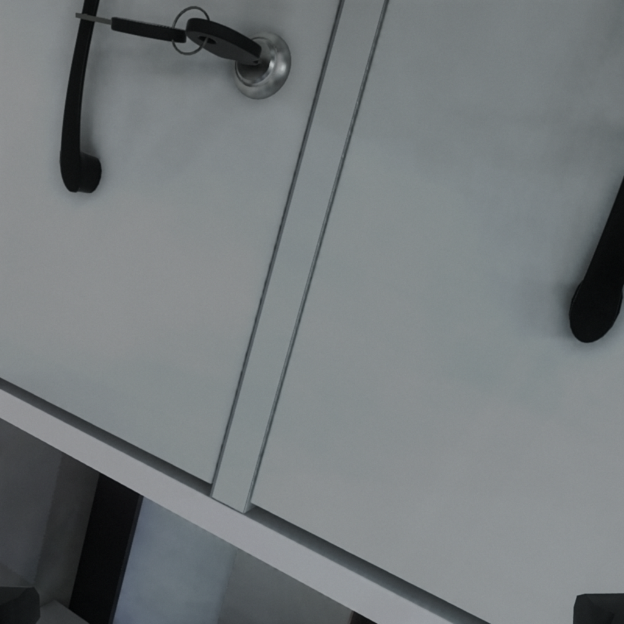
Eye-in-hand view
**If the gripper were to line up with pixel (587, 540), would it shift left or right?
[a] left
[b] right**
[b]

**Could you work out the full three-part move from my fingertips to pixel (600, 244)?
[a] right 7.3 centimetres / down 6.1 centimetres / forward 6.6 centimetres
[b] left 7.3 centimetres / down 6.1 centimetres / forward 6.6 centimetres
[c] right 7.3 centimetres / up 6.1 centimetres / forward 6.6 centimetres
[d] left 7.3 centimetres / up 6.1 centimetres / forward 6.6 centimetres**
[c]

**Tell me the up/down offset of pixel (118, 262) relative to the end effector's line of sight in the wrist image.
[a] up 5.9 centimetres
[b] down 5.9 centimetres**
[a]

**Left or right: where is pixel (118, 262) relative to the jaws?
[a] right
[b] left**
[b]

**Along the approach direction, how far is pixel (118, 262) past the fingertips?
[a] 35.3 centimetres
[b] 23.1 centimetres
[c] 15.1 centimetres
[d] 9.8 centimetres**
[c]

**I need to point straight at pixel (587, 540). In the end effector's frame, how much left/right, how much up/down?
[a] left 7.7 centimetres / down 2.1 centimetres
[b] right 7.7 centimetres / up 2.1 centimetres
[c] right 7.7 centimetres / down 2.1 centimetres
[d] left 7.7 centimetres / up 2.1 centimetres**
[c]

